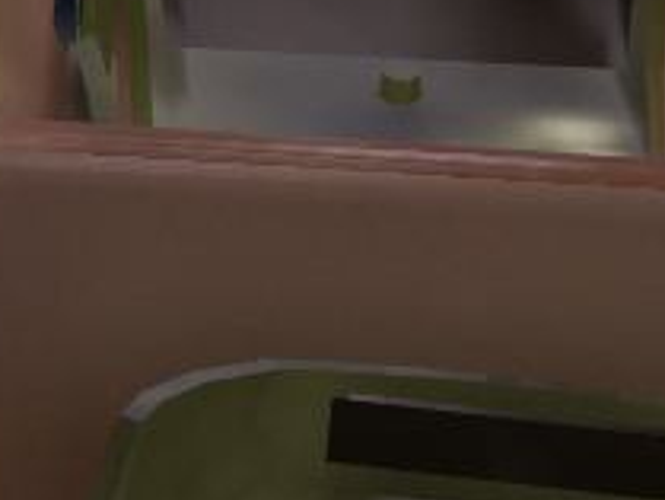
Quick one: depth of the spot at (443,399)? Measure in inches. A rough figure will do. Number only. 20
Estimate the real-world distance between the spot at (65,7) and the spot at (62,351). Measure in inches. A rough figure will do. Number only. 3
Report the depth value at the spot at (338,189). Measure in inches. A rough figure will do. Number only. 20
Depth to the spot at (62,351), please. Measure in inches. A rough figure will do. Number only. 20
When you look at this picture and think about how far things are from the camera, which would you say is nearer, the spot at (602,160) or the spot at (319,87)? spot at (602,160)
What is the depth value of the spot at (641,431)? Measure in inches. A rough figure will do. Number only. 20
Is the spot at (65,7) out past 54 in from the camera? No
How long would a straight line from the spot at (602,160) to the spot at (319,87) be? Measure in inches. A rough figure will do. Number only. 3
